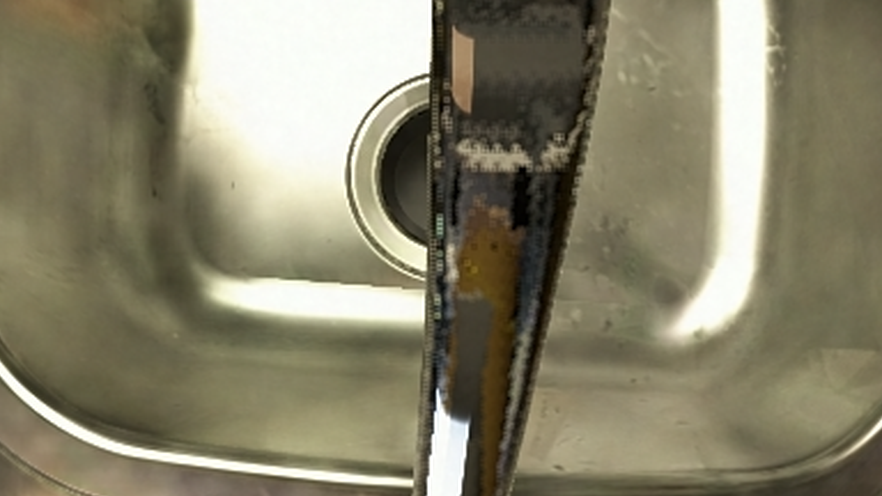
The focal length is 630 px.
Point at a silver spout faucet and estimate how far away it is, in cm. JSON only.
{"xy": [483, 295], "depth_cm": 10.7}
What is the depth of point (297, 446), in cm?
22.3
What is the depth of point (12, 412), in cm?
20.7
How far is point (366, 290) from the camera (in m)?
0.36
